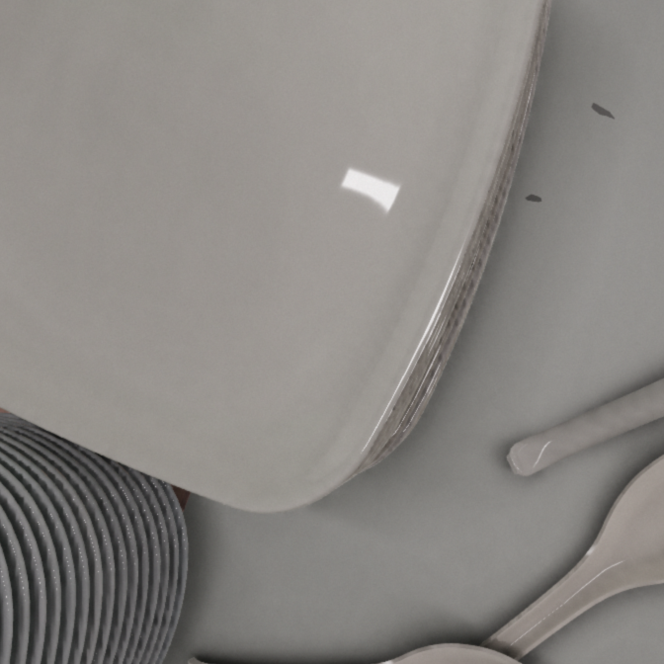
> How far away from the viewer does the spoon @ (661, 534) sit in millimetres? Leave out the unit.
303
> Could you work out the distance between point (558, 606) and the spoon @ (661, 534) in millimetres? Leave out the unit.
48
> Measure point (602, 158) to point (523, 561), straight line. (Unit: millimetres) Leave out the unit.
166
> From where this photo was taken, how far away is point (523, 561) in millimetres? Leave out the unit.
324
